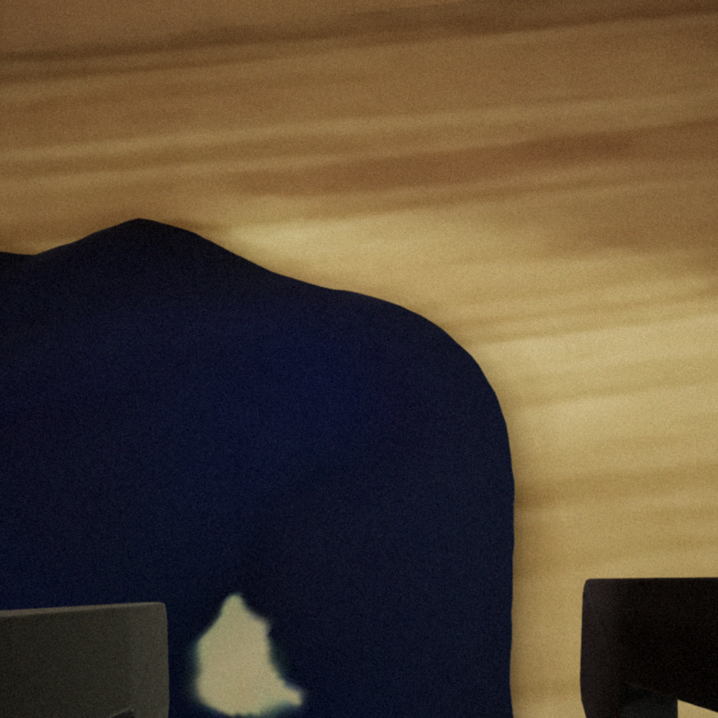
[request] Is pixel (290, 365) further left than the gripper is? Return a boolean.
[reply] True
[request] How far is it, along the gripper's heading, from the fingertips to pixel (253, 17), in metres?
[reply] Around 0.313 metres to go.
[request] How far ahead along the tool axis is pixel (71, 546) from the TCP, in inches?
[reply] That'd be 3.7 inches.
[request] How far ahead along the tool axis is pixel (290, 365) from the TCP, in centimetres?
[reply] Close to 13.8 centimetres.
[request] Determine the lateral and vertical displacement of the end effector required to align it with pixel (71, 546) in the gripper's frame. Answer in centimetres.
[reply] You'd move 6.7 centimetres left and 2.0 centimetres down.
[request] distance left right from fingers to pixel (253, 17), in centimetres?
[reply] Close to 5.0 centimetres left.
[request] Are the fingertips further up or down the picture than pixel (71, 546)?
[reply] The fingertips are further down in the picture.
